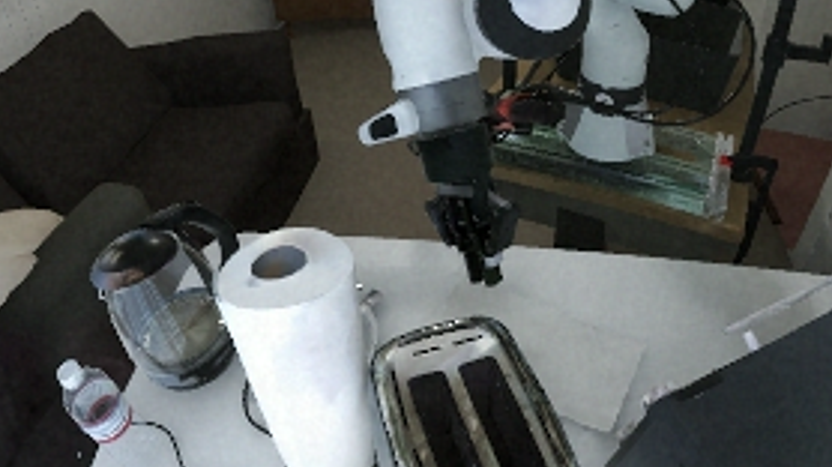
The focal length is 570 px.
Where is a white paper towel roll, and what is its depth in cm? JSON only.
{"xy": [285, 339], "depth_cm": 43.4}
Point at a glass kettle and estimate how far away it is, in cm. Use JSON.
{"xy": [151, 258], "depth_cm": 57.8}
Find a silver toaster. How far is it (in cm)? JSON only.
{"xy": [486, 447], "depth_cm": 46.0}
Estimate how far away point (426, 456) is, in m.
0.457
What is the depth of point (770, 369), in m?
0.470
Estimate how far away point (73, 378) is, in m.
0.491
